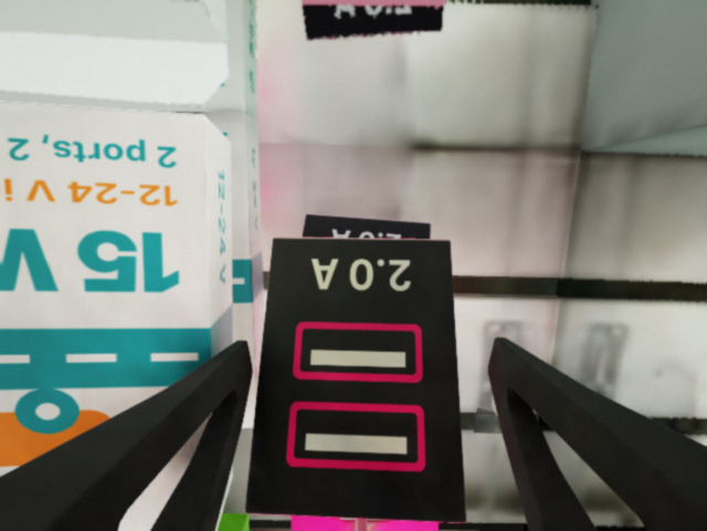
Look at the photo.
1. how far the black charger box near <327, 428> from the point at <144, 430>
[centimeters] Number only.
5.6
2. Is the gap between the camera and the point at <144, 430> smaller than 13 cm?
Yes
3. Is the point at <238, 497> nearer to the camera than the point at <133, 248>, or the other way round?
point at <133, 248>
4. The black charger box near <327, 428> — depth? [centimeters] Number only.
10.8
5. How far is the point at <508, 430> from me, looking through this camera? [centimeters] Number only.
9.9
